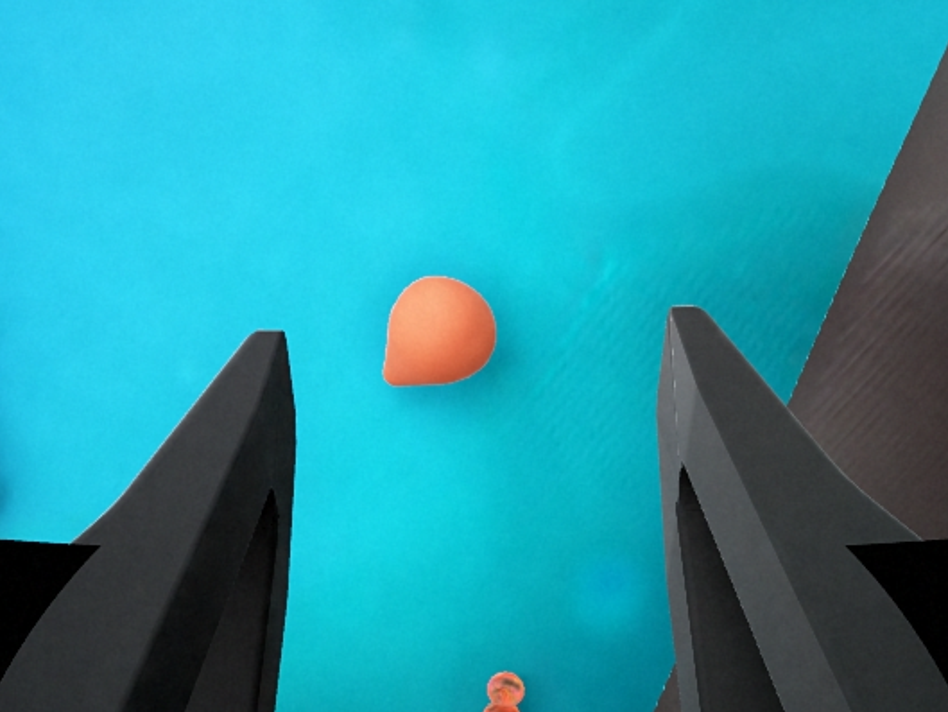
Q1. What distance along the pointing axis separates the jaws from pixel (42, 130)?
A. 3.0 centimeters
B. 7.1 centimeters
C. 4.6 centimeters
D. 2.0 centimeters
A1. C

Q2. Advance the TCP 3 centimeters along its approach direction: would it remain short of pixel (380, 520)?
A. Yes
B. No
A2. B

Q3. Pixel (380, 520): left or right of the hand?
A. right
B. left
A3. B

Q4. Side of pixel (42, 130) with respect to the end effector: left or right?
A. right
B. left
A4. B

